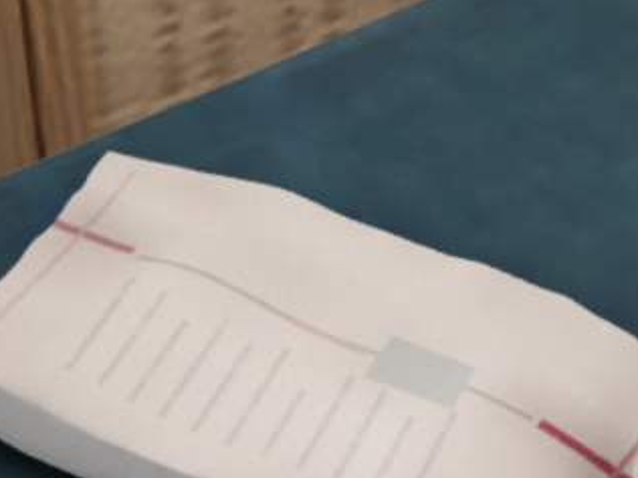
1. Determine whether pixel column 243, row 208 is positioned farther from the camera than pixel column 184, row 65. (yes/no)
no
2. which of pixel column 93, row 101 and pixel column 493, row 317 does the camera see from farther away
pixel column 93, row 101
3. Is the separation between pixel column 73, row 440 and the camera under 40 inches? (yes/no)
yes
4. What's the depth of pixel column 309, row 289 in this frame?
23.0 inches
5. Pixel column 19, row 176 — depth?
25.6 inches
